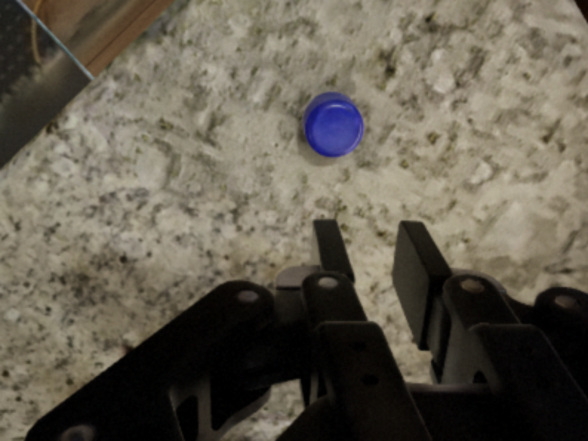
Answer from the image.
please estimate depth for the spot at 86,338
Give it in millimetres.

About 352 millimetres from the camera.

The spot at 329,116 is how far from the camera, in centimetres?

Roughly 28.1 centimetres.

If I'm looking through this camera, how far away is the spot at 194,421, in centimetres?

10.5 centimetres from the camera.

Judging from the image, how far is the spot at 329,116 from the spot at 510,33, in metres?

It comes to 0.103 metres.

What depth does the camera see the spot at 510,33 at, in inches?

It's roughly 11.5 inches from the lens.

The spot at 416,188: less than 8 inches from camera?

no

